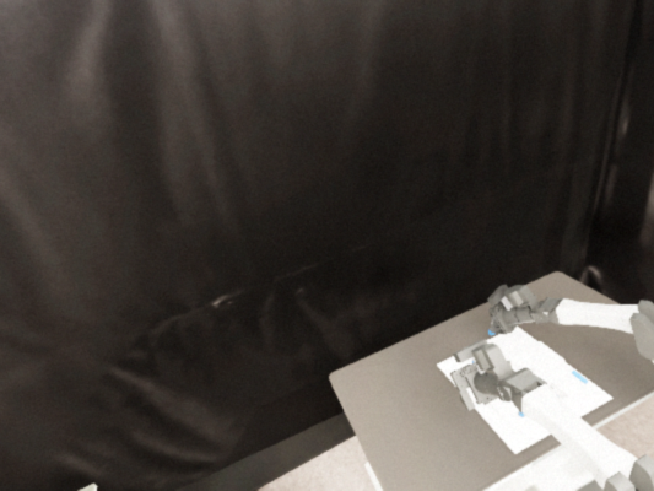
Range to the point at column 639, row 486?
Options: 14in | 8in | 24in
24in

Range to the point at column 482, row 467?
Options: 27in | 42in | 63in | 96in
42in

Range to the point at column 446, row 397?
Options: 101in | 50in
50in

